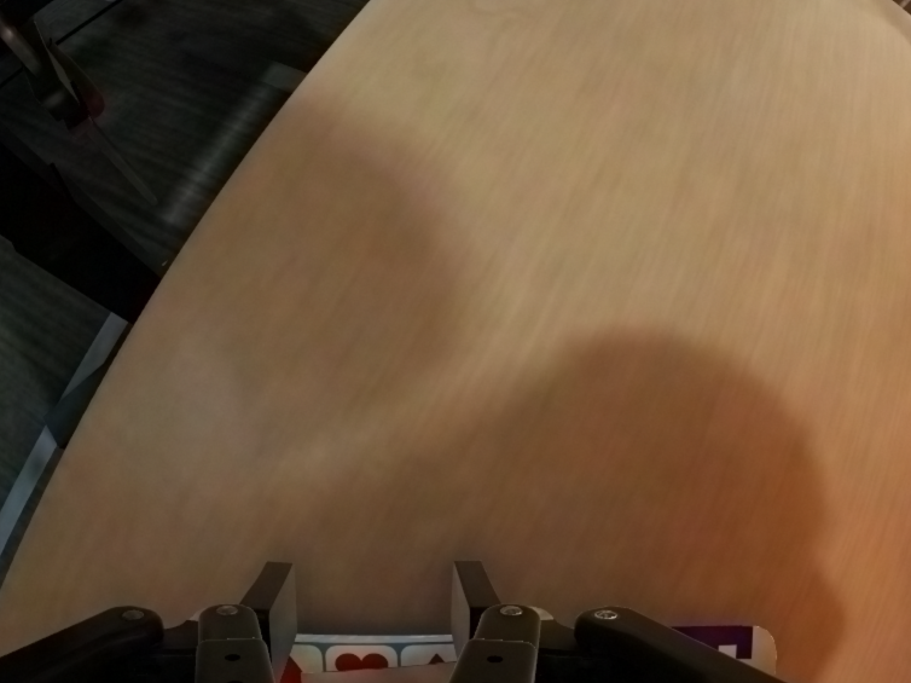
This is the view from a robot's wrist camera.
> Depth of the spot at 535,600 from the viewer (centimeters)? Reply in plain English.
It's about 18.8 cm away.
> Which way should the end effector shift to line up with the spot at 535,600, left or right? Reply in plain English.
It's right for the spot at 535,600.
